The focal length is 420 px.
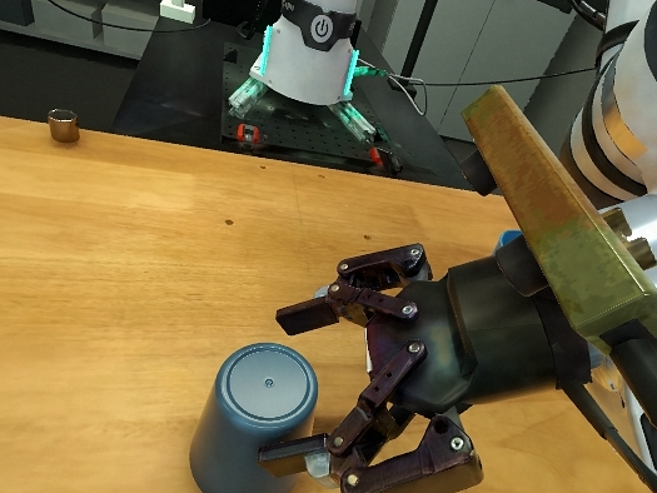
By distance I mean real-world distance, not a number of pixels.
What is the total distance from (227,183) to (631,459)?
0.469 m

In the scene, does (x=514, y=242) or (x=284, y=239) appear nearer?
(x=514, y=242)

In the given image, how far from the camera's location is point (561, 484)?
31.4 cm

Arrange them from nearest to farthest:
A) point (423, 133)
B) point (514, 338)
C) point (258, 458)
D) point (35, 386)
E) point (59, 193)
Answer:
point (514, 338), point (258, 458), point (35, 386), point (59, 193), point (423, 133)

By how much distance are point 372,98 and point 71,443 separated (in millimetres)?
900

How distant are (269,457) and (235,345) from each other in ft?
0.497

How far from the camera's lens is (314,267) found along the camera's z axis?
1.451ft

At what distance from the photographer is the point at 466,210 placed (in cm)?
62.0

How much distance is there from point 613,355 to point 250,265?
35.1cm

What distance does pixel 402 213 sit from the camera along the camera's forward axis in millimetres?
569

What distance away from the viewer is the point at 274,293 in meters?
0.400

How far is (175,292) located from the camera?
0.374 meters

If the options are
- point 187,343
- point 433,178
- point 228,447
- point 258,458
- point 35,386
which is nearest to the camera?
point 258,458

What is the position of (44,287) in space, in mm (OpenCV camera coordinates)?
(-222, 34, 348)

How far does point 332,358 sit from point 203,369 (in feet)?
0.342

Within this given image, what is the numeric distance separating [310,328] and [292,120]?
546 millimetres

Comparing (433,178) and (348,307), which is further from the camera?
(433,178)

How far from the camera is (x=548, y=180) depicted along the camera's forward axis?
0.440 feet

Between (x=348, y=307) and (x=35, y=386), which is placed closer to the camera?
(x=348, y=307)

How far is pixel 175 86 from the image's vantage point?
765mm

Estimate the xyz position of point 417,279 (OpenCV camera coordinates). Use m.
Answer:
(0.056, 0.021, 0.257)

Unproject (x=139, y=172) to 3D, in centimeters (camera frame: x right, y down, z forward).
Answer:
(-21.0, -8.2, 49.4)

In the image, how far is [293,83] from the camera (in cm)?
71.5
